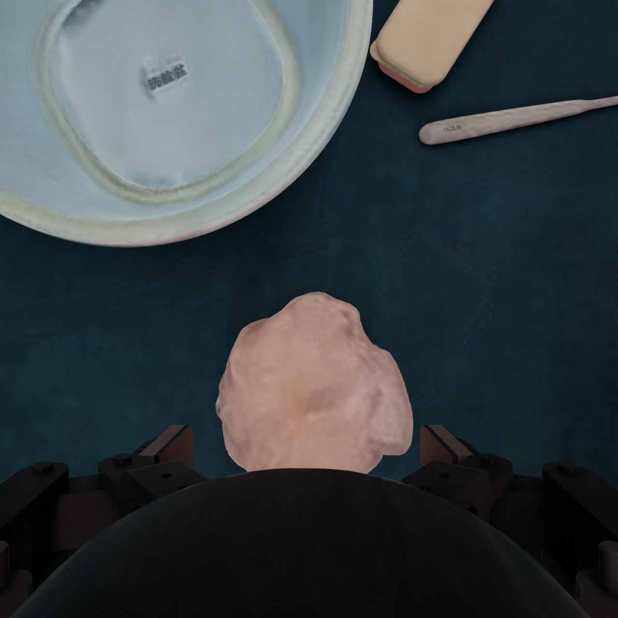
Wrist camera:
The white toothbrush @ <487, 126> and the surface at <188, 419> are 0.291 meters apart.
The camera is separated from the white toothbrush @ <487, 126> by 0.305 meters.
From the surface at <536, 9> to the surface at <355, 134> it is 0.155 meters.
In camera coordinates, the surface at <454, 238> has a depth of 0.313 meters.
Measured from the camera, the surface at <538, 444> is 0.315 meters away.
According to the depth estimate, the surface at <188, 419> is 0.313 meters from the camera.
